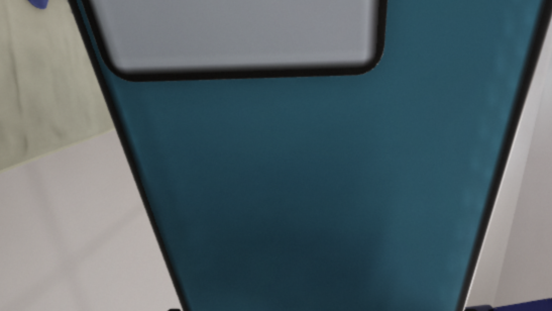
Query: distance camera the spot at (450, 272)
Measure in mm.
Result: 69 millimeters
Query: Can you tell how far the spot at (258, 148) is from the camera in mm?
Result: 64 millimeters
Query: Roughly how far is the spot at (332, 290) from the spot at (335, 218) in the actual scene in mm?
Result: 21 millimeters
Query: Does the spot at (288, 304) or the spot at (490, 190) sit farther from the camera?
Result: the spot at (288, 304)
